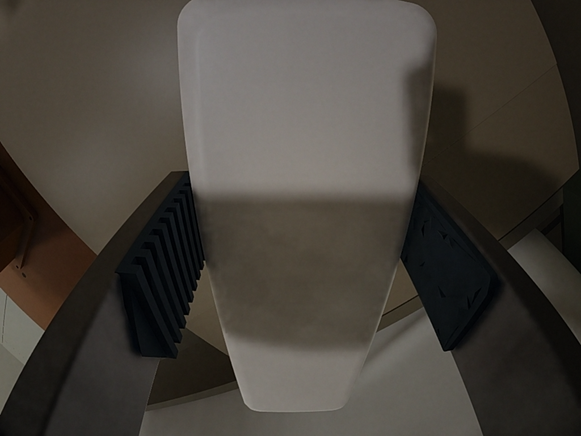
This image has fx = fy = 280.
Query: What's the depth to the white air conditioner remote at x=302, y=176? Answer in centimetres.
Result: Approx. 5.6cm
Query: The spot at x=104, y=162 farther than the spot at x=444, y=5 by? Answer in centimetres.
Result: Approx. 4.8cm
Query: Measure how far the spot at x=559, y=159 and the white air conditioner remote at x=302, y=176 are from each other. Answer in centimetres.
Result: Approx. 23.7cm
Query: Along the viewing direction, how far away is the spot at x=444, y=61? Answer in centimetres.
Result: Approx. 12.6cm
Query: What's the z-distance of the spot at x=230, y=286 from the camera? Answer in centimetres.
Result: Approx. 7.2cm
